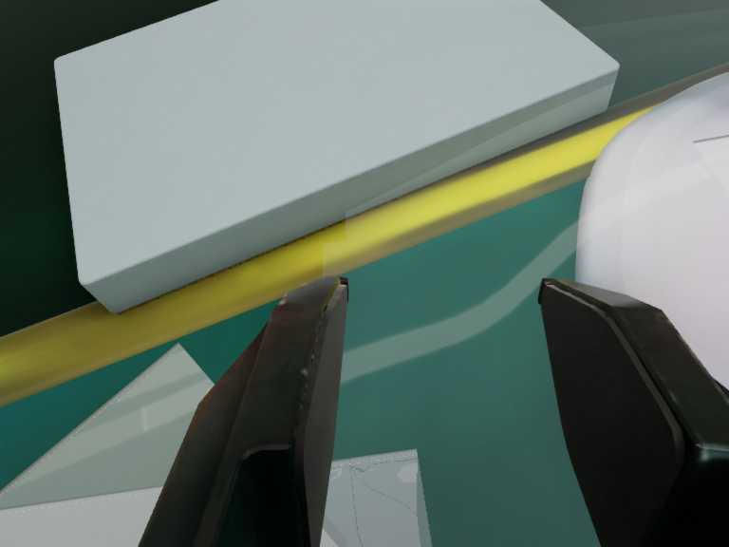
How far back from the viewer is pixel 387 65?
20.7cm

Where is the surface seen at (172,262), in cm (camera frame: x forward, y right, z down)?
(17.4, -6.3, -0.4)

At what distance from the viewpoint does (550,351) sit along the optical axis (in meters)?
0.099

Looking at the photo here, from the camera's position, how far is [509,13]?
0.705 ft

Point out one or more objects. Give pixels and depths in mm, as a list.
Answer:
- white box [189, 149]: 195 mm

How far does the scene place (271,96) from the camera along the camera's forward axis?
0.206 meters

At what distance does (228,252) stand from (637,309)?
137 mm

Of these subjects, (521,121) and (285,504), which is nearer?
(285,504)

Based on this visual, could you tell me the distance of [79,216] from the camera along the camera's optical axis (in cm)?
18.4

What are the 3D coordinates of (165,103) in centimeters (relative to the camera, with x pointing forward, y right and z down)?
(21.3, -8.0, -6.9)

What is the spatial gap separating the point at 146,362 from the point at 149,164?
72 millimetres

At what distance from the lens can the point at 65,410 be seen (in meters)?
0.167

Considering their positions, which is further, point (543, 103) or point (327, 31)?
point (327, 31)

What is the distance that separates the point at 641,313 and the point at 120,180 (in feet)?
0.580

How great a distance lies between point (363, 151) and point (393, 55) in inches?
2.12

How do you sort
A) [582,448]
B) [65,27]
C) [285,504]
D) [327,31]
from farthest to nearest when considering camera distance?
[65,27] > [327,31] > [582,448] > [285,504]

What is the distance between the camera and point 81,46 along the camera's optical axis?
284 millimetres

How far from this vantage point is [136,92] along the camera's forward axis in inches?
8.65
